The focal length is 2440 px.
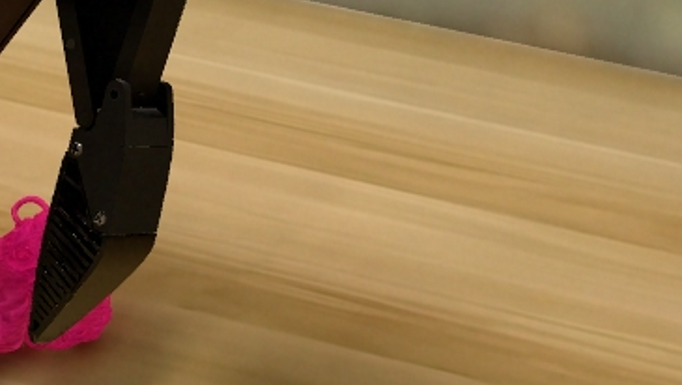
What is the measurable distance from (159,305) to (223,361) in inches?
1.84

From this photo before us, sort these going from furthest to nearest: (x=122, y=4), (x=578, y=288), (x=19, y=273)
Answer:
(x=578, y=288) > (x=19, y=273) > (x=122, y=4)

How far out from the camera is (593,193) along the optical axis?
3.369 feet

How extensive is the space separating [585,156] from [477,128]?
51 millimetres

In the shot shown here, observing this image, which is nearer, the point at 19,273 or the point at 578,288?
the point at 19,273

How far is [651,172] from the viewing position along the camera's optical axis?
1051mm

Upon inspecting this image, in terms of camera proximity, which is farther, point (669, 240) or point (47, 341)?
point (669, 240)

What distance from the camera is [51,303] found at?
818mm

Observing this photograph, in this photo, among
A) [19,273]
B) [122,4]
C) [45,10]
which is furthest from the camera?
[45,10]

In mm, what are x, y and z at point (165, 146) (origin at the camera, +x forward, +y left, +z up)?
(813, 59, 15)

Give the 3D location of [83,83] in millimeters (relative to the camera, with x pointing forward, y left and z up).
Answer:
(803, 85, 36)

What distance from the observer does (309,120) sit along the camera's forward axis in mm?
1073

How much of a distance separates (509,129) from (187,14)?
0.188 meters

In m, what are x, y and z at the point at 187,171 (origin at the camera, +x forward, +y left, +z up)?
(1.014, 0.064, 0.009)

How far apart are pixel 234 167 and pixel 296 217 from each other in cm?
5.2

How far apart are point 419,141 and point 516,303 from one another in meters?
0.152

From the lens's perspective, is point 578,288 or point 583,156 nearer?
point 578,288

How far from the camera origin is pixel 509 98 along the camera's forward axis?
3.661 ft

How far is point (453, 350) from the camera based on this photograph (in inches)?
35.04

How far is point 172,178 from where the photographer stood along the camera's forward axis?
1006mm

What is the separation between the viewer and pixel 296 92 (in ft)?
3.613

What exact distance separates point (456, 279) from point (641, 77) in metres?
0.247

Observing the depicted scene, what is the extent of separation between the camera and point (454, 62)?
1.151 m
